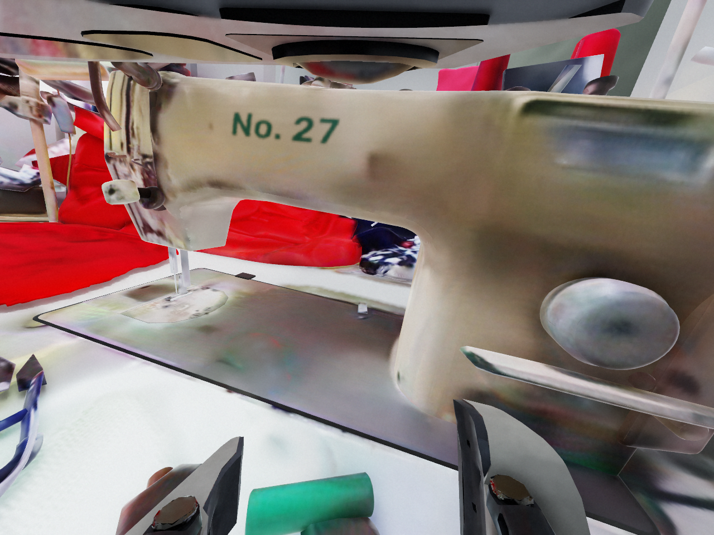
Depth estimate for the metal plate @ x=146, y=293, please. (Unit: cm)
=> 27.1 cm.
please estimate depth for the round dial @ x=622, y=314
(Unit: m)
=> 0.101 m.
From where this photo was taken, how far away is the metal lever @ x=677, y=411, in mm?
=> 104 mm.
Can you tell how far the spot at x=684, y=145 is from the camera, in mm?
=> 98 mm.
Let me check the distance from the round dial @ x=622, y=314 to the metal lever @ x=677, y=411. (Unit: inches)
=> 2.1 in.
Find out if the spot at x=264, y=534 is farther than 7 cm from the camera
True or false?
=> True.
